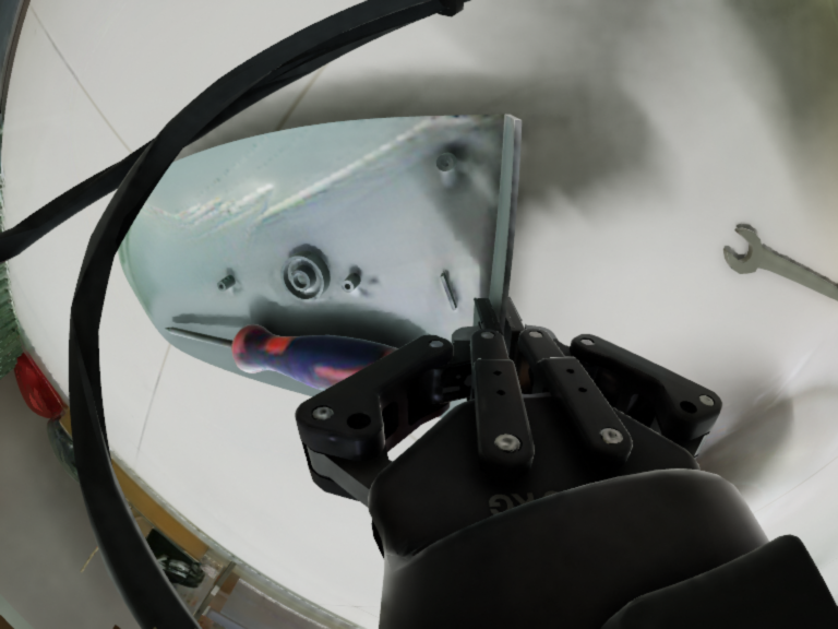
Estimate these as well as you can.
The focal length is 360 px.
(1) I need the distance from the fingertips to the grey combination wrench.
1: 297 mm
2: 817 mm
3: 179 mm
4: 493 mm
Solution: 3
